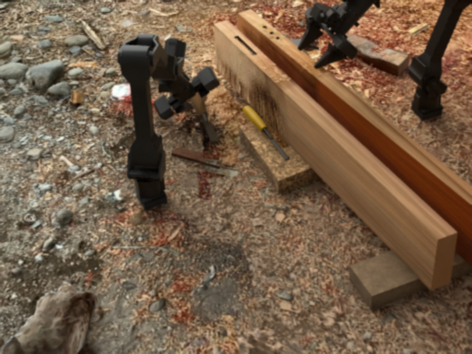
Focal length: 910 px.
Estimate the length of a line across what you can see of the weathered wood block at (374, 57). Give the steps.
Real span ≈ 7.0 cm
Edges: (371, 66), (379, 45)
Span in pixels = √((379 − 371)² + (66 − 45)²) = 22 px
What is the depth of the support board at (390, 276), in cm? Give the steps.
Real span ≈ 12.5 cm
Edges: (356, 289), (409, 269)
Span in pixels = √((409 − 356)² + (289 − 269)²) = 57 px
Depth = focal length × real span ÷ span in pixels = 910 × 12.5 ÷ 57 = 199.6 cm
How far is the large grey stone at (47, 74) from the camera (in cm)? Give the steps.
Real span ≈ 11.0 cm
Edges: (27, 80), (63, 70)
Span in pixels = √((63 − 27)² + (80 − 70)²) = 37 px
Depth = focal length × real span ÷ span in pixels = 910 × 11.0 ÷ 37 = 270.5 cm
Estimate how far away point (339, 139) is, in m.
2.116
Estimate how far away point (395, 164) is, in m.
2.099
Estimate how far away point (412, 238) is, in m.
1.946
